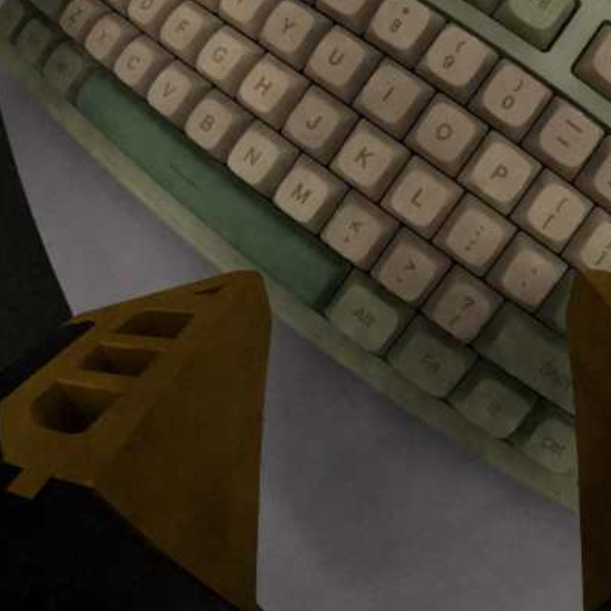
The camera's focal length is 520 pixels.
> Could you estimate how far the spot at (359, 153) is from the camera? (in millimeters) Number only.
140
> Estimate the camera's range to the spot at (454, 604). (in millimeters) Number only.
198
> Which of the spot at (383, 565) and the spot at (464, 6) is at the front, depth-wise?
spot at (464, 6)
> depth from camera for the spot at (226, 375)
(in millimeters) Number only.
81
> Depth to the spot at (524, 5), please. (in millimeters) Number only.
111
